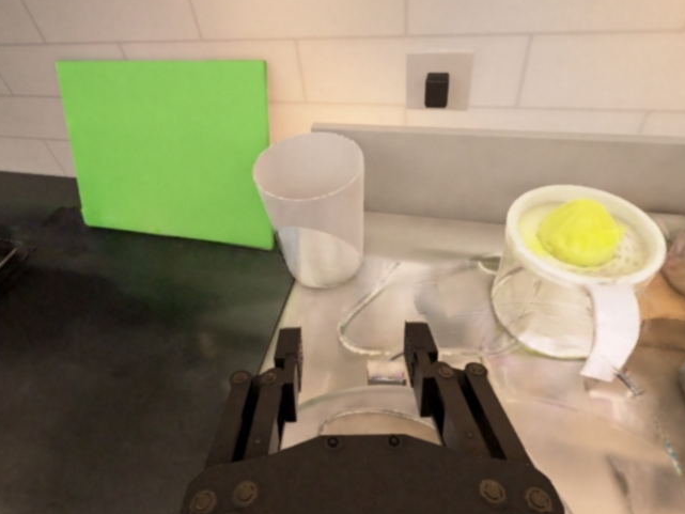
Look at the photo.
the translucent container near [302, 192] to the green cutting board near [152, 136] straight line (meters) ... 0.274
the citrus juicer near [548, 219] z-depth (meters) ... 0.499
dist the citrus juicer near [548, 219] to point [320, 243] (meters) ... 0.275
